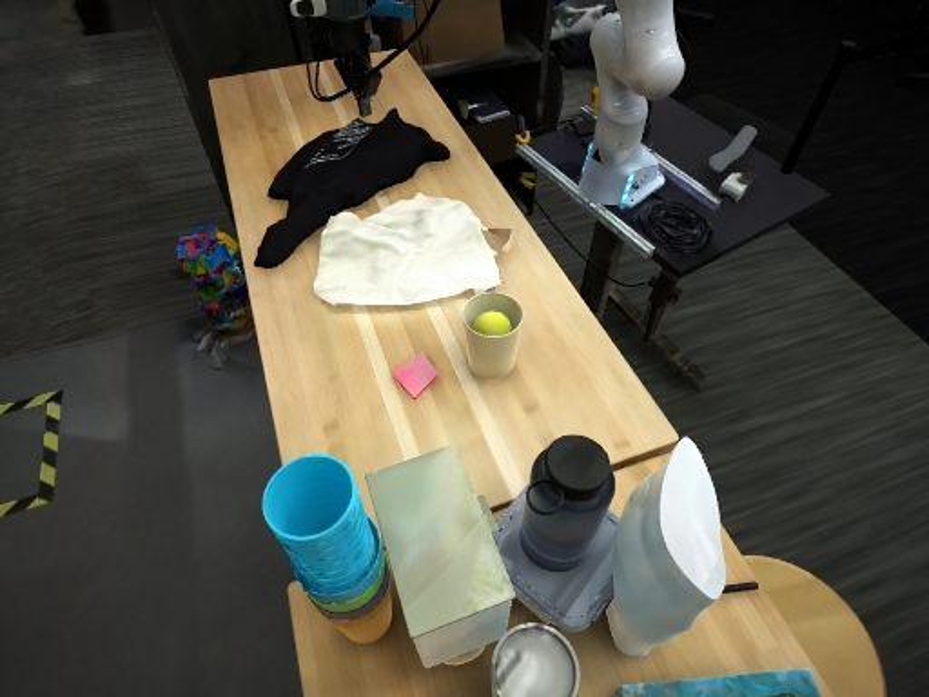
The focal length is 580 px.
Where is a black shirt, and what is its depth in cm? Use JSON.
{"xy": [338, 182], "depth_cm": 125.3}
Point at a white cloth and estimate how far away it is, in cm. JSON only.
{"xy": [430, 258], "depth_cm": 115.5}
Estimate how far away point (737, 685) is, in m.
0.646
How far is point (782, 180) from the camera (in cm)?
150.8
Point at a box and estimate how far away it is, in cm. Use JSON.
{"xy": [494, 621], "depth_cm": 60.0}
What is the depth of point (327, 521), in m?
0.577
